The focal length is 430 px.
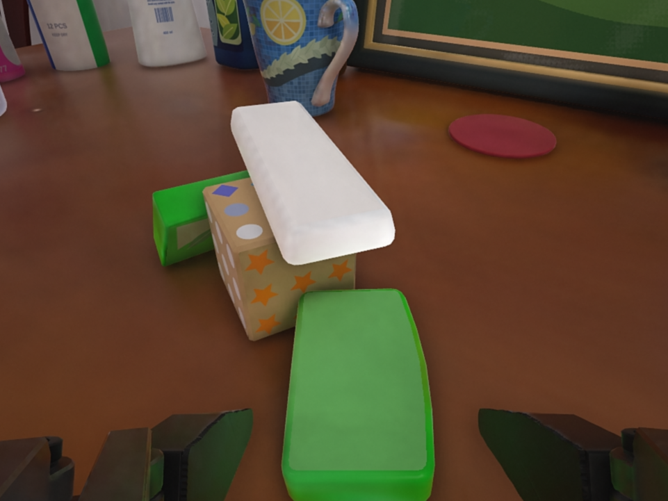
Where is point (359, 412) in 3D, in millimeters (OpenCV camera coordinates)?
(8, 53, 141)

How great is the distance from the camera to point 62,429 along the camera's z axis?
160mm

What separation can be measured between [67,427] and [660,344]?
0.812 feet

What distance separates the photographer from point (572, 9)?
0.400 m

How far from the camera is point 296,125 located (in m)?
0.218

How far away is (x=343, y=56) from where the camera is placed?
0.340m

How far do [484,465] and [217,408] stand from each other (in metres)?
0.100

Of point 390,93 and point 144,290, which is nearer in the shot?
point 144,290

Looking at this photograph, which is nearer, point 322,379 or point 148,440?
point 148,440

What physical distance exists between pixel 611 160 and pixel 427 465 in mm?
312

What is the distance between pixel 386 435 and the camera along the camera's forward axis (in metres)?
0.135

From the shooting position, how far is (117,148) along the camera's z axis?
352 millimetres

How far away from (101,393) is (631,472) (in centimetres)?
17.6

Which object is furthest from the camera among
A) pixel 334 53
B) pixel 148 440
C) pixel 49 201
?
pixel 334 53

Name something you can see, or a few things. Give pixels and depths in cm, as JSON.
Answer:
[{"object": "white rectangular block", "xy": [308, 228], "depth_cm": 14.8}, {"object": "white shampoo bottle", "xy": [154, 10], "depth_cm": 50.0}, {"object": "red round coaster", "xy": [514, 130], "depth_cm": 37.0}, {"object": "green tissue pack", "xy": [356, 452], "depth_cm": 13.1}]

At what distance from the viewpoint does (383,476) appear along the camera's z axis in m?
0.125

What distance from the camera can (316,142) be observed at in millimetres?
201

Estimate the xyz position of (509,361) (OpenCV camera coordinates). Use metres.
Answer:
(0.075, 0.048, 0.183)
